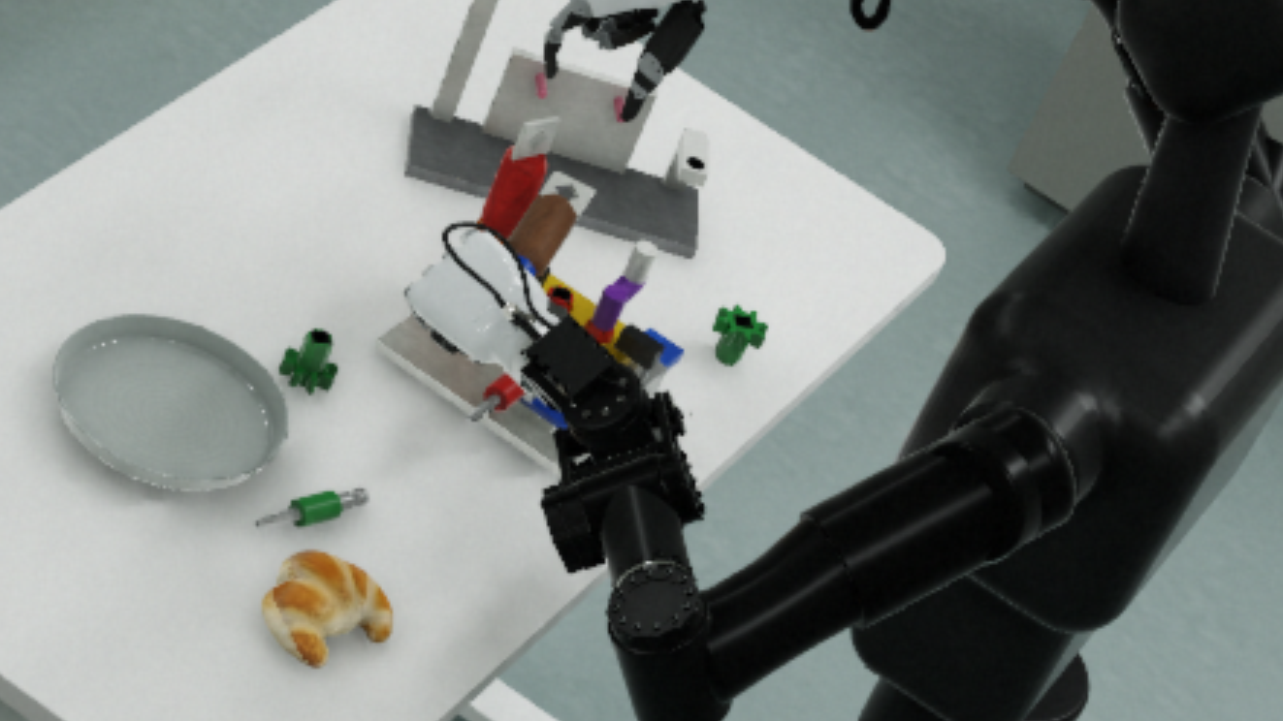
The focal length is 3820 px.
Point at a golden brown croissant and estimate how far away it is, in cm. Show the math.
Position in the image: (315, 611)
Edges: (302, 551), (337, 636)
Apparent size = √((337 − 302)² + (636 − 551)²) = 92 px
Real size ≈ 6.8 cm
Distance from the camera = focal length × real size ÷ apparent size = 3820 × 6.8 ÷ 92 = 282.3 cm
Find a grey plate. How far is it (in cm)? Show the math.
Position in the image: (109, 393)
Edges: (61, 348), (275, 456)
Apparent size = √((275 − 61)² + (456 − 348)²) = 240 px
Real size ≈ 18.6 cm
Distance from the camera = focal length × real size ÷ apparent size = 3820 × 18.6 ÷ 240 = 296.1 cm
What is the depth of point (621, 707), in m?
4.03
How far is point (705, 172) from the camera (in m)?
3.30
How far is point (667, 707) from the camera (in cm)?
256.0
